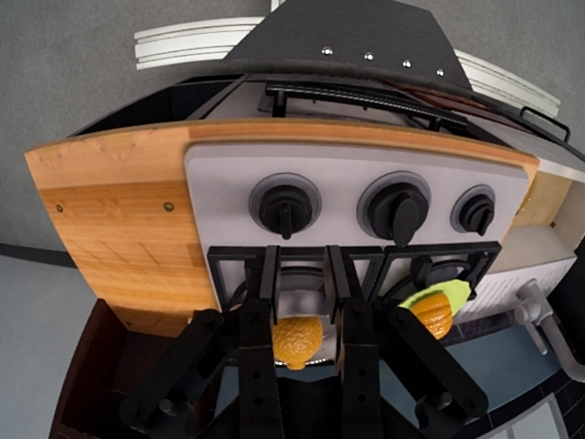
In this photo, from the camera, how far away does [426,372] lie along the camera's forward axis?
0.076m

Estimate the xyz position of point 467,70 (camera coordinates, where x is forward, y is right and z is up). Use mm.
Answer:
(475, 440, 374)

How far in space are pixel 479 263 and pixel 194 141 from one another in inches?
10.83

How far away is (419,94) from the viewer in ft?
1.437

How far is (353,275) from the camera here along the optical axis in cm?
12.2

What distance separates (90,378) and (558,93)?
5.256ft

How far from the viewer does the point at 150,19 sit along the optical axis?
1.617 ft

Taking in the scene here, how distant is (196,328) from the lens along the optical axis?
9.0 centimetres

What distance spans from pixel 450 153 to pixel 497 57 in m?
0.833

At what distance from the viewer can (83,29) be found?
458 mm

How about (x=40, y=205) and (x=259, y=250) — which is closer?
(x=259, y=250)

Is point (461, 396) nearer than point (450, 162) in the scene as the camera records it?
Yes

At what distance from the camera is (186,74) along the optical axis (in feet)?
1.993

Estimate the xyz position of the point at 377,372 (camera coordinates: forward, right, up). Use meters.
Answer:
(0.071, 0.028, -0.050)

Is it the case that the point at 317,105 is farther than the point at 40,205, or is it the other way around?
the point at 40,205

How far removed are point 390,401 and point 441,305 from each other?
0.134 meters

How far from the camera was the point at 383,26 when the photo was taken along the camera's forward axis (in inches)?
16.81
